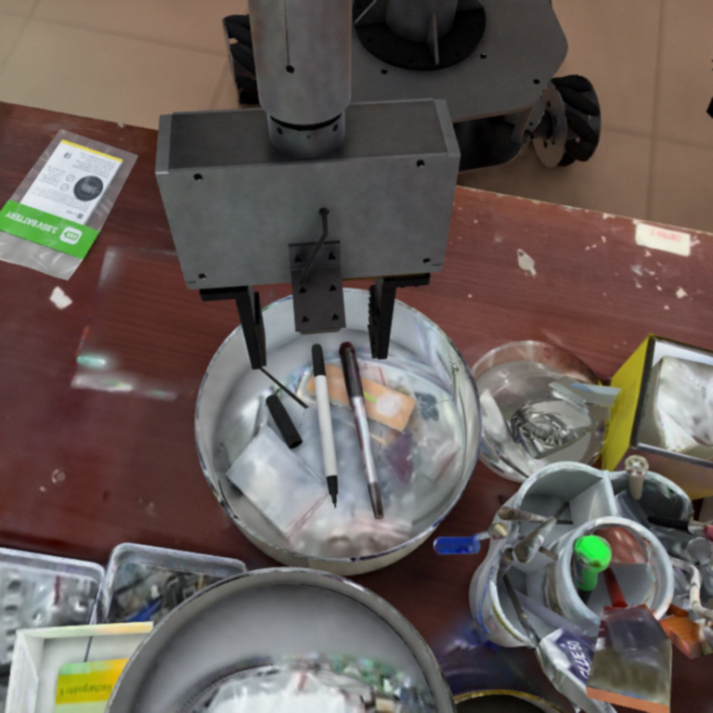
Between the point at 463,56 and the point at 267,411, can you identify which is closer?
the point at 267,411

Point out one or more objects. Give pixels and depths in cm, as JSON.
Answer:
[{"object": "battery package", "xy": [69, 184], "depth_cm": 68.9}, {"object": "translucent sachet", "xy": [285, 487], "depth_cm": 56.0}, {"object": "round biscuit tub", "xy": [416, 324], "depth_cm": 57.2}]

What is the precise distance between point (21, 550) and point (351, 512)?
0.250m

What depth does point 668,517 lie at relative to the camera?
0.517 metres

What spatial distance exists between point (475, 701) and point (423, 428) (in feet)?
0.658

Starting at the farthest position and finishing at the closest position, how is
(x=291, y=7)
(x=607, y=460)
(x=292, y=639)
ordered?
(x=607, y=460) > (x=292, y=639) > (x=291, y=7)

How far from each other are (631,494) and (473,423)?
12.1 centimetres

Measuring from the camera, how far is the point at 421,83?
51.80 inches

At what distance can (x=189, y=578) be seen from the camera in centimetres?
55.6

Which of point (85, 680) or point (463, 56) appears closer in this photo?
point (85, 680)

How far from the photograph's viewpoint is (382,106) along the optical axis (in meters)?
0.365

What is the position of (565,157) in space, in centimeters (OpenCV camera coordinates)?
(44.3, -42.2, 155.4)

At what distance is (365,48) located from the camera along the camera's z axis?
4.405 feet

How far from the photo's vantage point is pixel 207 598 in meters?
0.447

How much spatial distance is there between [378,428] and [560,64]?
3.387 ft

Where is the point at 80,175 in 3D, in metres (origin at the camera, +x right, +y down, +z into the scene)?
(-0.261, -0.172, 0.694)

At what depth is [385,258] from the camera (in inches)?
15.67

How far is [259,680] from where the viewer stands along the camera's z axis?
45.2cm
